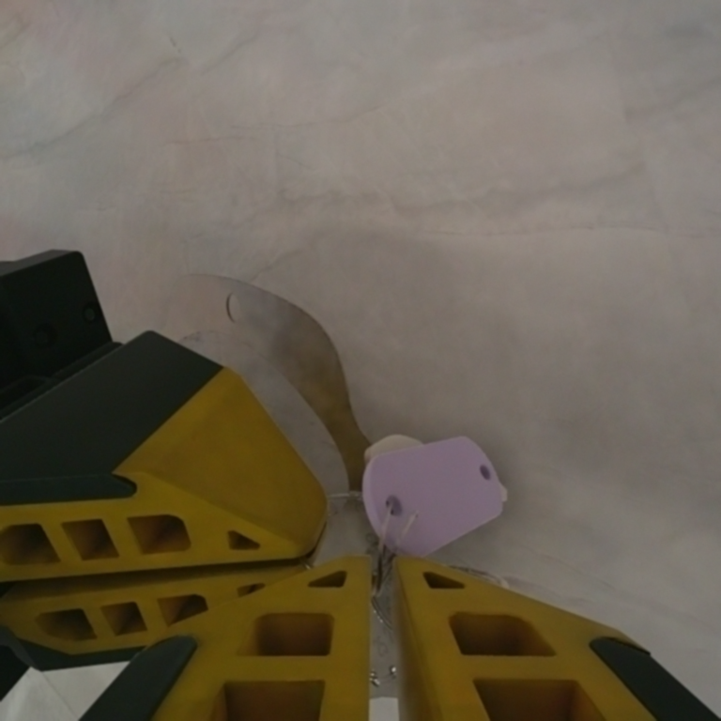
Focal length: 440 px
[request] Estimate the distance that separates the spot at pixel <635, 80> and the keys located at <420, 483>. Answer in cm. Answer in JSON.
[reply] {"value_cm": 16.9}
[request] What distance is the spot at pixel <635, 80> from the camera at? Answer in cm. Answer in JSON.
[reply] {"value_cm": 16.2}
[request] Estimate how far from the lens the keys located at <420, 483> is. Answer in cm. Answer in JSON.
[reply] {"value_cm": 9.6}
